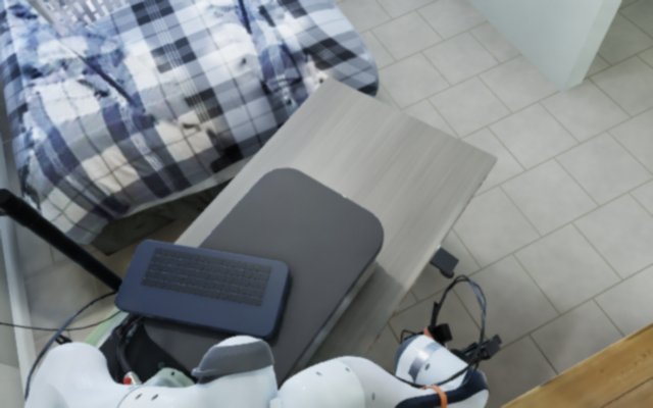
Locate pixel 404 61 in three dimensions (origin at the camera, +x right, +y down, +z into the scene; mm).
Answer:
(420, -766, 2627)

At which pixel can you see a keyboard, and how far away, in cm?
(162, 288), 107.9 cm

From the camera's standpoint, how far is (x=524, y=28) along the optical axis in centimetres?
246.4

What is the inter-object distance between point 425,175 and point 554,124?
1258 mm

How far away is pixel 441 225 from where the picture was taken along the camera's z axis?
4.340ft

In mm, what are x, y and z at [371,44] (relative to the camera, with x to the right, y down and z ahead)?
(253, -888, 2716)

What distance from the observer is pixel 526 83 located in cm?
247.1

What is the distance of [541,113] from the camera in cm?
236.8

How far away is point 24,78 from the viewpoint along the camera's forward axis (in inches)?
71.39

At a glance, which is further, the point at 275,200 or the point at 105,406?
the point at 275,200

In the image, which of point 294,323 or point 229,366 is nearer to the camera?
point 229,366

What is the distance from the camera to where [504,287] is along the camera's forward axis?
1964 millimetres

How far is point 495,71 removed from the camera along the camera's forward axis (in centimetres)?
252.8

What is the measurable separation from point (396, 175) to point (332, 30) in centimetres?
70.8

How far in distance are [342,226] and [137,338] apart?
0.579m

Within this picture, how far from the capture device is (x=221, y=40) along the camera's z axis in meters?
1.782

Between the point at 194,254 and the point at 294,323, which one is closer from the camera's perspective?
the point at 294,323

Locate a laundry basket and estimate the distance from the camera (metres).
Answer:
(83, 3), 1.829 metres

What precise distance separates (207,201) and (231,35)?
0.694 m
